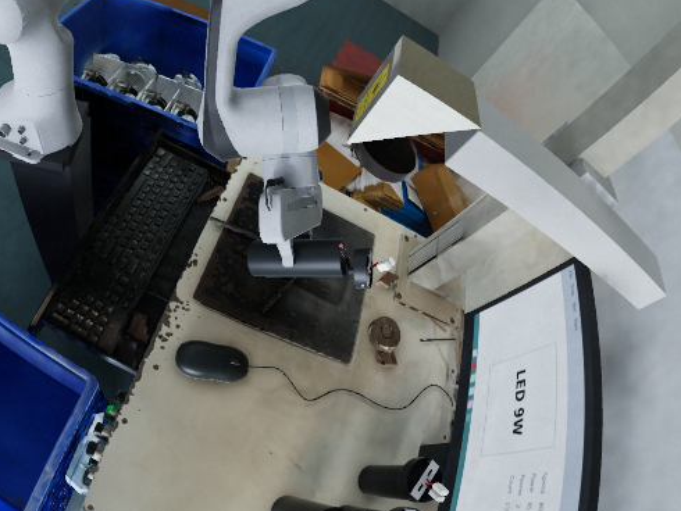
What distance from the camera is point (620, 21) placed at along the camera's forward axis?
3.978 ft

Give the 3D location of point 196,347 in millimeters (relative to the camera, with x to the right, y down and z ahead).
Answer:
(-222, 148, 589)

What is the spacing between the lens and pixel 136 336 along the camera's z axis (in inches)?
24.71

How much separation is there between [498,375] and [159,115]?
0.86 meters

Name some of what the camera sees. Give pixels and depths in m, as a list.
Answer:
- black cylinder [327, 254]: 0.615 m
- black keyboard [134, 252]: 0.685 m
- monitor [542, 327]: 0.586 m

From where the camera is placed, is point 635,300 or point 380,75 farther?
point 635,300

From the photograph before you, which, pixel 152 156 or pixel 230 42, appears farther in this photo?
pixel 152 156

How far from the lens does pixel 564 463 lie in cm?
42.8

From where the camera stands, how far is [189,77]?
1118 mm

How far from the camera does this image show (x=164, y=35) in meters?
1.04

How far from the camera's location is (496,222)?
698 millimetres

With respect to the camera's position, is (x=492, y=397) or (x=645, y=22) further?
(x=645, y=22)

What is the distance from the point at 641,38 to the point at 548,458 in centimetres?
151.7

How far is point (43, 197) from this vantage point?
69.7 cm

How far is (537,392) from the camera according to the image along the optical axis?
53.5cm

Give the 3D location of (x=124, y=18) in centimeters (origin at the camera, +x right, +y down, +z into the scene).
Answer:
(-67.0, -75.7, 98.6)

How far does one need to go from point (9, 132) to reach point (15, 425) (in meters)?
0.71

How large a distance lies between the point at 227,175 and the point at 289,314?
0.35 metres
